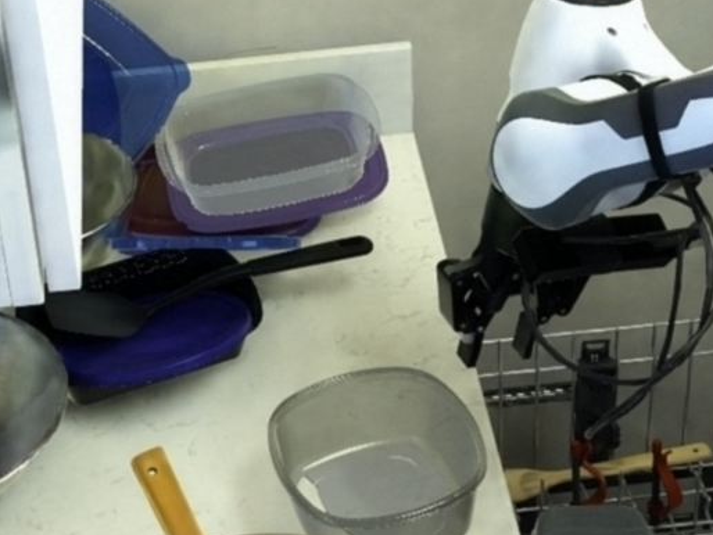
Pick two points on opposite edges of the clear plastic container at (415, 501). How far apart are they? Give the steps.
Actual size ≈ 17.2 cm
Edges: (291, 500), (478, 426)
Apparent size = √((478 - 291)² + (500 - 426)²) = 201 px
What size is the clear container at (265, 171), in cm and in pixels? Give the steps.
Actual size ≈ 22.5 cm
Edges: (161, 166), (379, 122)
Apparent size = √((379 - 161)² + (166 - 122)²) = 222 px
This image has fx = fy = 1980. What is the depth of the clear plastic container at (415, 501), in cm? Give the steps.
Distance = focal length · actual size / apparent size = 1980 · 17.2 / 201 = 169.4 cm
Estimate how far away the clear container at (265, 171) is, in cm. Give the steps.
Distance = focal length · actual size / apparent size = 1980 · 22.5 / 222 = 200.7 cm
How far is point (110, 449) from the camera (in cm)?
176.3
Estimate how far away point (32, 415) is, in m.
1.761
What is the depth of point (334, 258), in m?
1.872
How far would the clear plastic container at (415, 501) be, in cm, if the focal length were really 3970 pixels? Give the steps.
Distance = focal length · actual size / apparent size = 3970 · 17.2 / 201 = 339.7 cm
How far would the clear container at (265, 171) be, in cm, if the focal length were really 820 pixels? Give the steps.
Distance = focal length · actual size / apparent size = 820 · 22.5 / 222 = 83.1 cm
